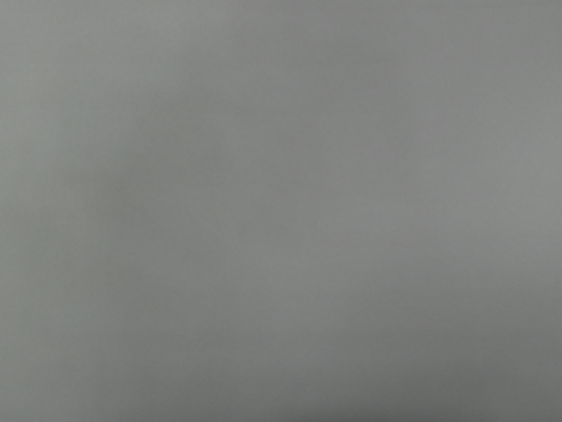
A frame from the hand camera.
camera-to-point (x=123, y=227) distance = 0.14 metres
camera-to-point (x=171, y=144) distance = 0.13 metres
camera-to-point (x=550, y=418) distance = 0.13 metres
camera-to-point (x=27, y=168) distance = 0.14 metres
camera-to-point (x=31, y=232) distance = 0.14 metres
